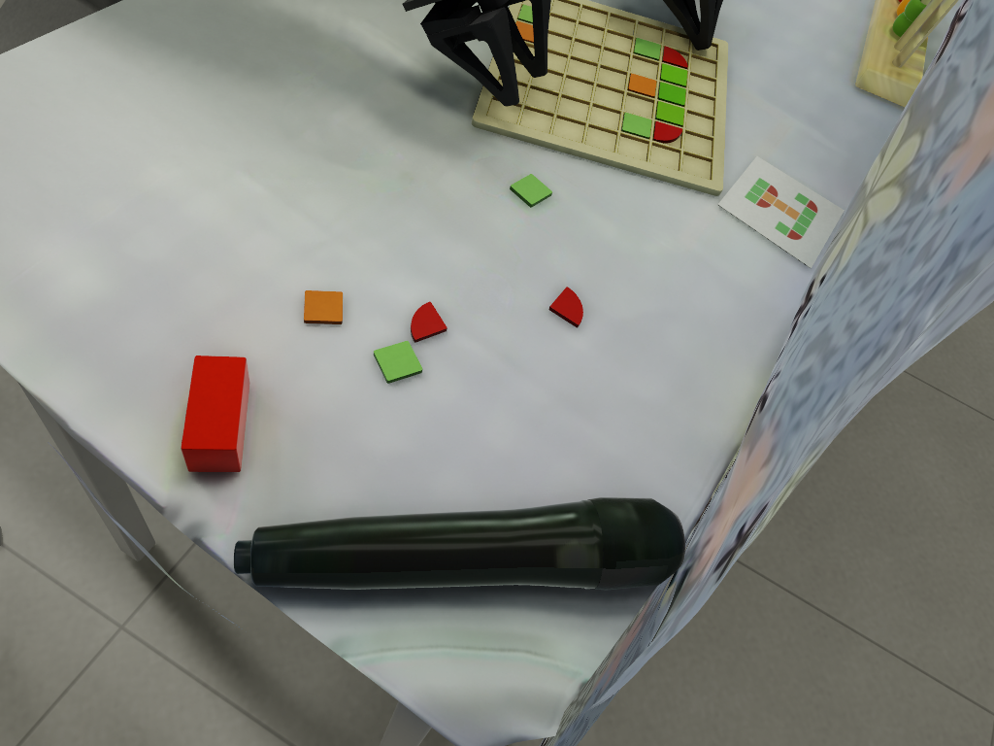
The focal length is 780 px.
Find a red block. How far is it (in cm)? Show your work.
Pixel: (222, 386)
Edges: (209, 472), (221, 356)
Size in the image = √((221 − 209)² + (472 − 356)²) = 117 px
Real size ≈ 6.7 cm
Distance from the camera = focal length × real size / size in the image = 780 × 6.7 / 117 = 44.7 cm
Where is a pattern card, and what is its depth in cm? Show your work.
Pixel: (802, 208)
Edges: (737, 179), (827, 239)
Size in the image = √((827 − 737)² + (239 − 179)²) = 108 px
Real size ≈ 9.1 cm
Distance from the camera = focal length × real size / size in the image = 780 × 9.1 / 108 = 65.7 cm
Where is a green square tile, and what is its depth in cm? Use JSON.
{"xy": [531, 187], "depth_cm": 61.5}
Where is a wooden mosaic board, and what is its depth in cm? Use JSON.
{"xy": [580, 66], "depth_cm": 71.4}
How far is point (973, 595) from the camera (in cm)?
135.2
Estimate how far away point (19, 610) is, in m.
1.06
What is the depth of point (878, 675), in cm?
124.1
